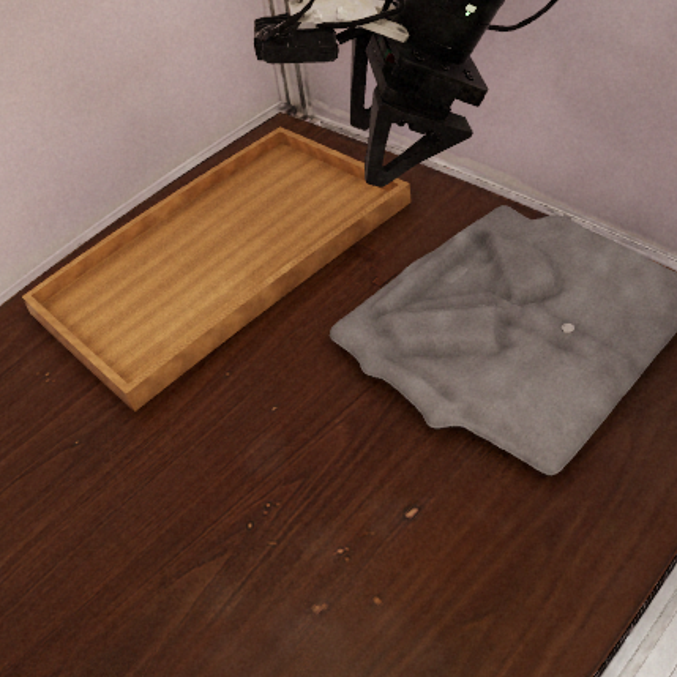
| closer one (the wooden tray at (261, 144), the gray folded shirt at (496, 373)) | The gray folded shirt |
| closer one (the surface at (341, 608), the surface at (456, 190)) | The surface at (341, 608) |
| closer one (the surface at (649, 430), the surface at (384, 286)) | The surface at (649, 430) |
